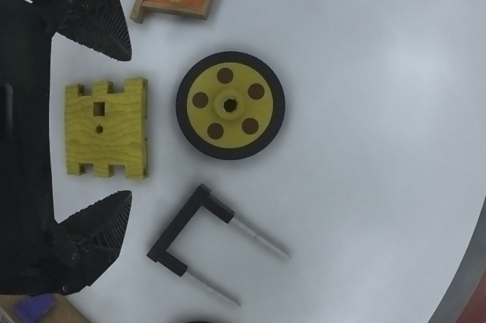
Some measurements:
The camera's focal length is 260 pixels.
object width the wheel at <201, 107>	3.1 in
